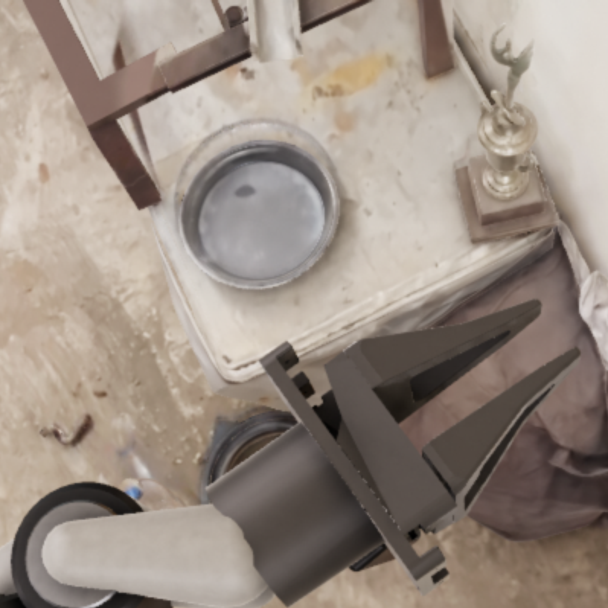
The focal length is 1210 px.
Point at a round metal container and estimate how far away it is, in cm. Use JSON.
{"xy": [258, 192], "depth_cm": 124.6}
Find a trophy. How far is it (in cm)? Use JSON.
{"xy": [523, 203], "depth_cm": 115.0}
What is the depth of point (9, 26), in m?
1.933
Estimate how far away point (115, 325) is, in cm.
178.1
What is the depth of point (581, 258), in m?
1.214
